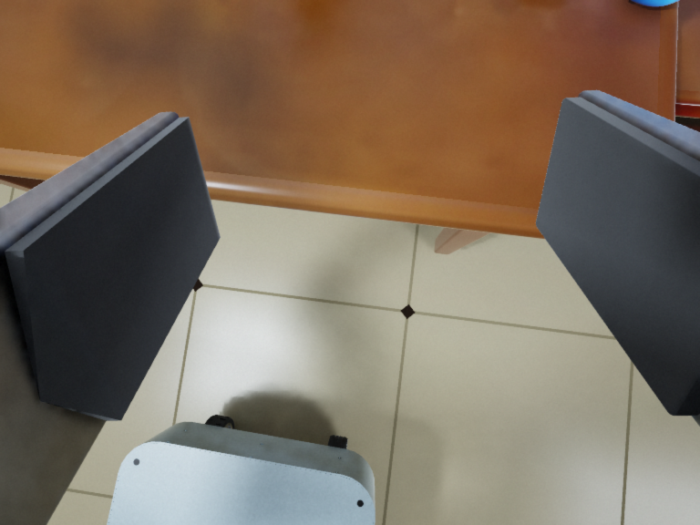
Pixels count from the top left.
(1) Tell me the distance from the camera to the spot at (192, 199). Reply in plain English.
Solution: The distance between the lens and the spot at (192, 199) is 8.5 centimetres.
(2) how about the spot at (174, 254), is it farther than 3.8 centimetres from the camera
Answer yes or no.
Solution: Yes.
(3) The spot at (70, 283) is how far from the camera? Reply in plain English.
Solution: The z-distance from the camera to the spot at (70, 283) is 5.0 centimetres.
(4) Is the spot at (57, 175) nearer the camera than the spot at (252, 487), or is it the reverse? Reply in plain English.
Solution: In the depth comparison of the spot at (57, 175) and the spot at (252, 487), the closer one is the spot at (57, 175).
